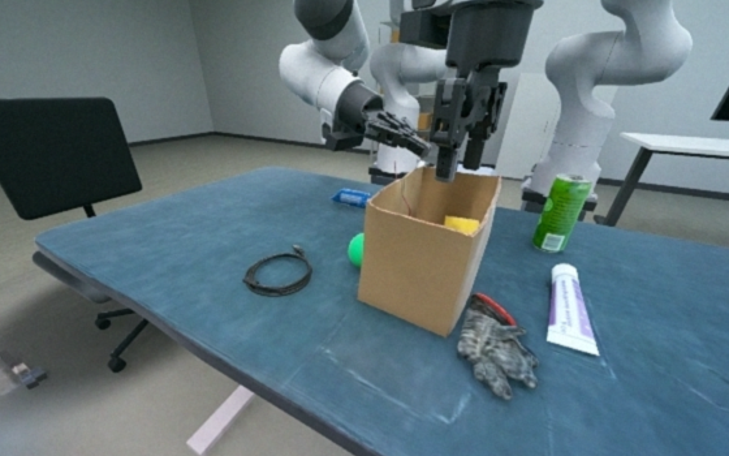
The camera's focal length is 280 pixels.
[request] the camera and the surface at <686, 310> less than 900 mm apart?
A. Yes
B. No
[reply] A. Yes
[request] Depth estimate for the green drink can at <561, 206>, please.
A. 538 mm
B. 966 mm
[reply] A. 538 mm
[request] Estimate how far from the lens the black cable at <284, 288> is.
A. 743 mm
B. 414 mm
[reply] B. 414 mm
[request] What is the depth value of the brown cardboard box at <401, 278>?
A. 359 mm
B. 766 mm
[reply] A. 359 mm
